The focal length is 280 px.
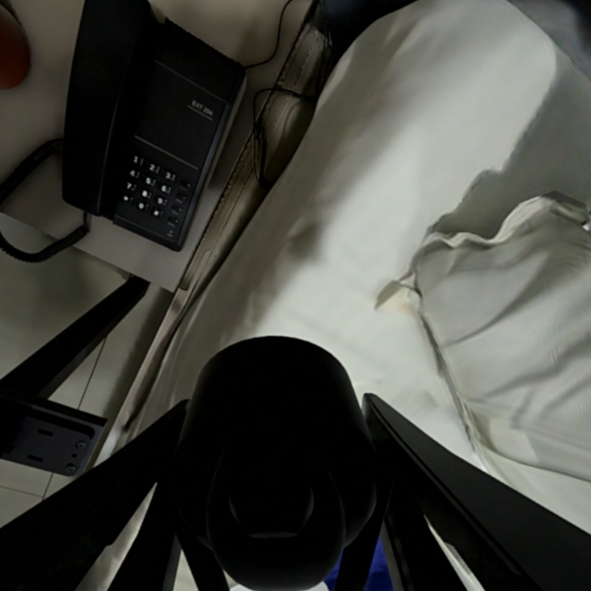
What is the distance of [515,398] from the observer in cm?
19.1

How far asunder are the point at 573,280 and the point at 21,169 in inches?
18.34

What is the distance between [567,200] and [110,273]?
0.819 metres

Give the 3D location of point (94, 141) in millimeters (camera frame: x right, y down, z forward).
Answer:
(-190, -140, 242)

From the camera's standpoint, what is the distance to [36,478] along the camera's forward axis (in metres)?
0.845

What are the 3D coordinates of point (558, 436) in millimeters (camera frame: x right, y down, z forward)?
(155, 87, 192)

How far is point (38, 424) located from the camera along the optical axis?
25.8 centimetres

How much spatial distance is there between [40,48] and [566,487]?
59.1 centimetres

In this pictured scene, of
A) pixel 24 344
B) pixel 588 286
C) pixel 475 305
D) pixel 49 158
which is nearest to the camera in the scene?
pixel 588 286

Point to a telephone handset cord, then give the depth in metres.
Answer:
(29,257), 0.310 metres

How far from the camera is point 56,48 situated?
263mm

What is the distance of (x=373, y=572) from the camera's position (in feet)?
1.007

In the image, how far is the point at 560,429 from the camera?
18.6 cm

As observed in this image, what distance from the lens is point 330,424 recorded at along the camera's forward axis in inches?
2.45

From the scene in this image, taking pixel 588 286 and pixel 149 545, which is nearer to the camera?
pixel 149 545

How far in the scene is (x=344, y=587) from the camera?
71 mm

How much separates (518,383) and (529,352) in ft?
0.096

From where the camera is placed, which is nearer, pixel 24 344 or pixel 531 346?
pixel 531 346

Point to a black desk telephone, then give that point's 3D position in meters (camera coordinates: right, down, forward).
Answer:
(175, 142), at (-0.125, -0.151, 0.273)
